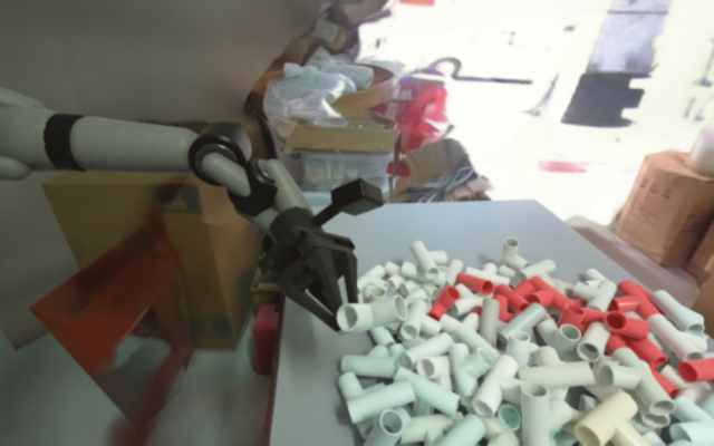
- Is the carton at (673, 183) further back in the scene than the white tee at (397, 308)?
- Yes.
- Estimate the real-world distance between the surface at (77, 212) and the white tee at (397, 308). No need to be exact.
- 107 centimeters.
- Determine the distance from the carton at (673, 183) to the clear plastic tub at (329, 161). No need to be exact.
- 162 centimeters.
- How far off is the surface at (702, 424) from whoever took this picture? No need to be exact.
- 36 centimeters.
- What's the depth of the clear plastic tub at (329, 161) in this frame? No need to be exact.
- 127 centimeters.
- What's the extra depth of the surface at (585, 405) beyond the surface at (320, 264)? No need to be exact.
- 5 centimeters.
